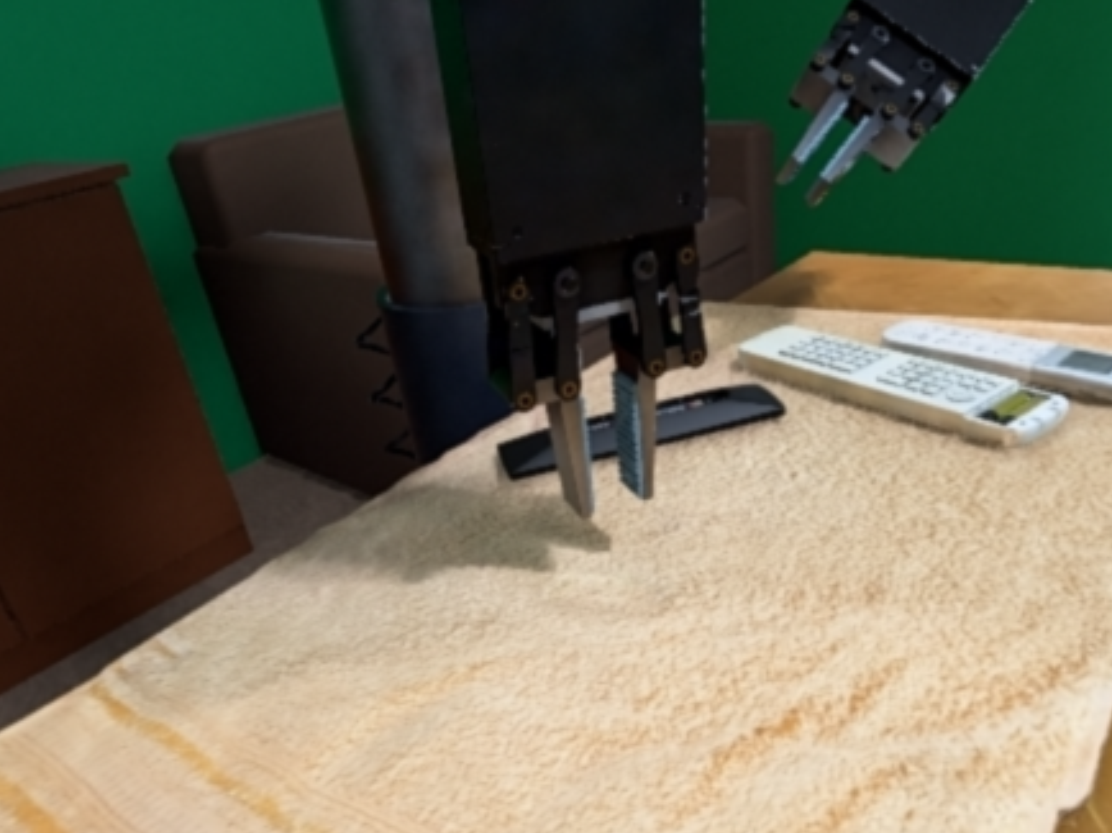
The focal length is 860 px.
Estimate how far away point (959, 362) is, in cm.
55.0
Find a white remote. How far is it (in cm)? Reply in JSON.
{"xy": [793, 352], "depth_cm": 58.5}
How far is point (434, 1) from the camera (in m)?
0.312
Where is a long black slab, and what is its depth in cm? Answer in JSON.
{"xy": [726, 416], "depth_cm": 53.0}
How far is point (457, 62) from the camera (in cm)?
30.6
